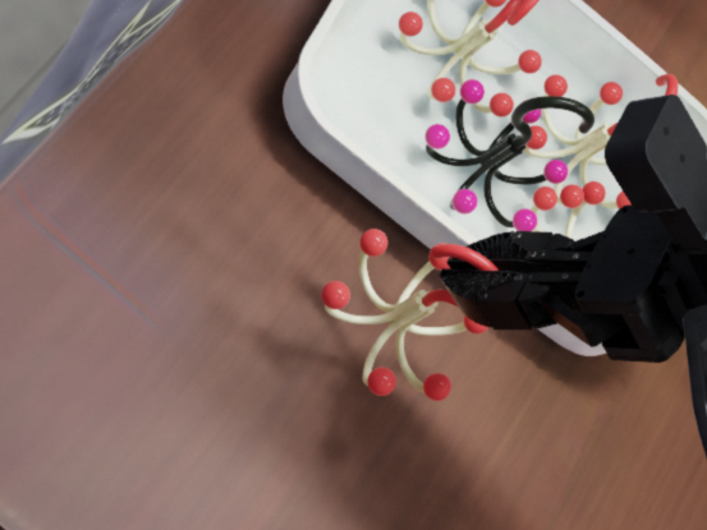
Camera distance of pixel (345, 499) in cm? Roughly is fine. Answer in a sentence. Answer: It's roughly 108cm from the lens.
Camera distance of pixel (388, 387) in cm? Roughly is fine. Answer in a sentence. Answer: It's roughly 102cm from the lens.
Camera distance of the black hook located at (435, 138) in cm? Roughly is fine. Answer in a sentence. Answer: It's roughly 116cm from the lens.
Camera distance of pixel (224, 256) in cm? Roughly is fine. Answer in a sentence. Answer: It's roughly 110cm from the lens.
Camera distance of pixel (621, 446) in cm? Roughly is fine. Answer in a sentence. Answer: It's roughly 121cm from the lens.
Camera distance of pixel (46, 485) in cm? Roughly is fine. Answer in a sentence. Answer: It's roughly 98cm from the lens.
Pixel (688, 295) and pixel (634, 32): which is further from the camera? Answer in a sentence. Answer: That's pixel (634, 32).
